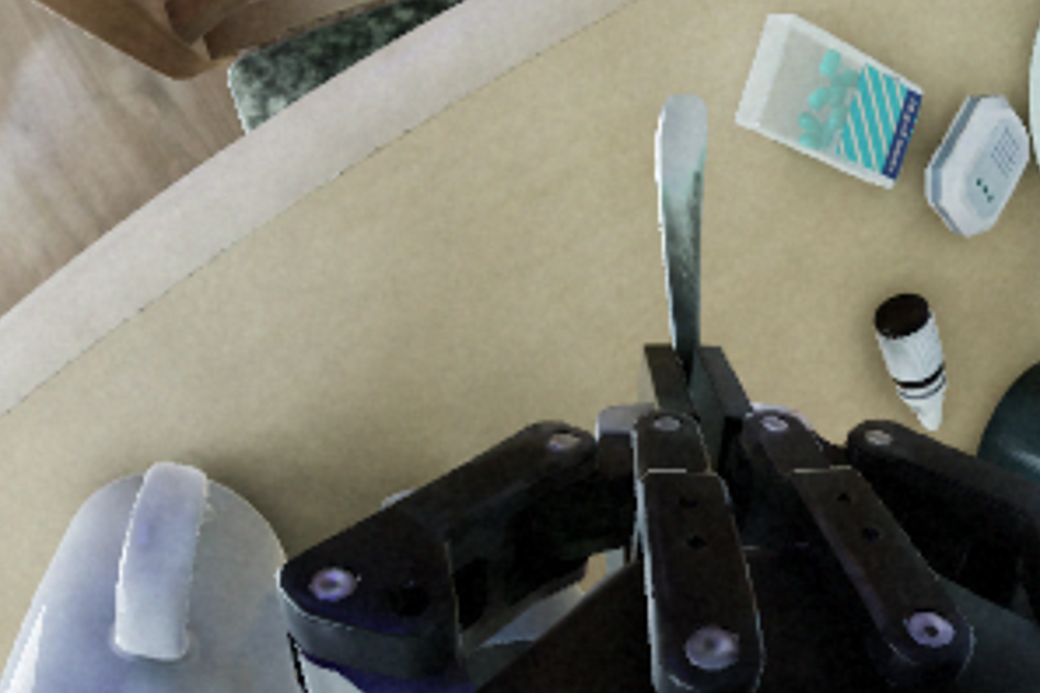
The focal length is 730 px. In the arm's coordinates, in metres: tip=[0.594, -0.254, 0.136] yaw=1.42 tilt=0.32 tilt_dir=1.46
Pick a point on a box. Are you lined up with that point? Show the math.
Box: pixel (824, 92)
Where the gripper would land: (557, 278)
Offset right in the image ≈ 0.093 m
Offset up in the image ≈ 0.067 m
Image right, in the arm's axes = (cos(yaw), sin(yaw)) = (cos(1.42), sin(1.42)) = (0.150, 0.989)
Image up, in the arm's axes = (-sin(yaw), cos(yaw)) = (-0.989, 0.150)
Move = offset right · image right + offset up · image up = 0.093 · (0.150, 0.989) + 0.067 · (-0.989, 0.150) = (-0.052, 0.102) m
Goal = tip + move = (0.594, -0.254) + (-0.052, 0.102) = (0.542, -0.152) m
Length of the move = √((-0.052)² + 0.102²) = 0.114 m
Lined up (within 0.02 m)? 0.114 ≥ 0.02, so no
